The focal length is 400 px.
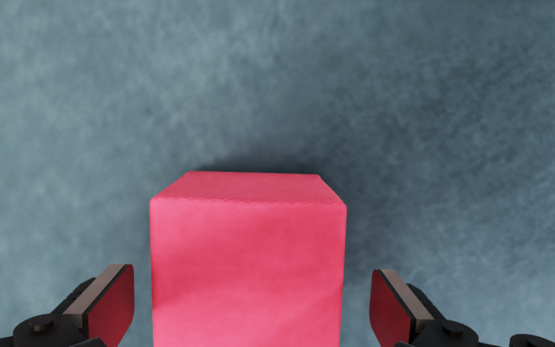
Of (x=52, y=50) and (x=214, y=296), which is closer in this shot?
(x=214, y=296)

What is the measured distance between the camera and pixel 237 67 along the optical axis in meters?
0.202

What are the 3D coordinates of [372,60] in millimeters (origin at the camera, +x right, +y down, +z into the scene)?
(48, -57, 204)

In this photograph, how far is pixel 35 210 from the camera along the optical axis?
20.9 centimetres

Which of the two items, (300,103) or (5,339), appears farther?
(300,103)

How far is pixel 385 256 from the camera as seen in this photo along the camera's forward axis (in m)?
0.221

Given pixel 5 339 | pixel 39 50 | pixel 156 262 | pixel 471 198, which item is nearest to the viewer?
pixel 5 339

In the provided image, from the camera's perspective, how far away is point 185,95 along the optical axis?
0.666 feet

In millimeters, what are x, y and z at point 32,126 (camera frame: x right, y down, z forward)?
(-124, -24, 202)

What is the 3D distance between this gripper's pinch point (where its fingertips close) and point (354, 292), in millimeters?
93

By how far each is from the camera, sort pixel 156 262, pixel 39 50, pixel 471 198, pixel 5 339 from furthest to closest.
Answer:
1. pixel 471 198
2. pixel 39 50
3. pixel 156 262
4. pixel 5 339

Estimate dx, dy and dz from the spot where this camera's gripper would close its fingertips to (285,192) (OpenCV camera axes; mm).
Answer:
(12, -34, 10)

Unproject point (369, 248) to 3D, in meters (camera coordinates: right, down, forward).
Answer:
(0.050, 0.041, 0.219)

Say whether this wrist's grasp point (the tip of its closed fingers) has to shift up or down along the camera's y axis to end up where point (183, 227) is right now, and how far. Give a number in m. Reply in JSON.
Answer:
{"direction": "up", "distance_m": 0.023}

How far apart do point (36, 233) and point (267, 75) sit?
14.7cm

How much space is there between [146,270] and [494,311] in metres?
0.197

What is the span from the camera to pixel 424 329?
0.101 metres

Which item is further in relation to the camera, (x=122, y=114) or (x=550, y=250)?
(x=550, y=250)

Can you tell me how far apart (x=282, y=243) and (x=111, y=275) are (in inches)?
2.27

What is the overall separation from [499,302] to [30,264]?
259 millimetres

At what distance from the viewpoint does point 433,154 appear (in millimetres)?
213

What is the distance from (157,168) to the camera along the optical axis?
0.208m

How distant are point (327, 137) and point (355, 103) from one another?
0.023 m

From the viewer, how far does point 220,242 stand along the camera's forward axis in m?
0.142

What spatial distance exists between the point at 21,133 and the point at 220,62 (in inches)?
4.21

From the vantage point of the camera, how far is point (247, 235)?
0.468 ft

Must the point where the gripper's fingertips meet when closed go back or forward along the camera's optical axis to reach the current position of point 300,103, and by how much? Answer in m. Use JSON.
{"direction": "forward", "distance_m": 0.056}
